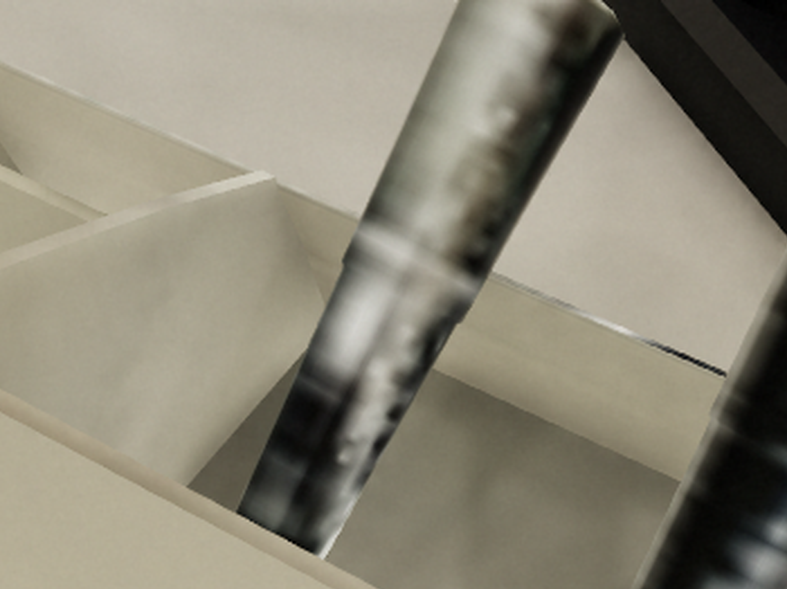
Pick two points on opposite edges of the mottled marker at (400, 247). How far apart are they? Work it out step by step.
Real size: about 1.8 cm
Edges: (357, 223), (479, 292)
Size in pixels = sqrt((479 - 357)^2 + (292 - 223)^2) = 140 px
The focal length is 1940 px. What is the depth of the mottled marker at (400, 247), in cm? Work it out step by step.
Distance = focal length * real size / size in pixels = 1940 * 1.8 / 140 = 24.9 cm
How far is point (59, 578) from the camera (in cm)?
19.3
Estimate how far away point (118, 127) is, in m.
0.275
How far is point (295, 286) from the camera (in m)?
0.303
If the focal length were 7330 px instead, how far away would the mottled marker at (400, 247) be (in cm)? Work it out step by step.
Distance = focal length * real size / size in pixels = 7330 * 1.8 / 140 = 94.2 cm
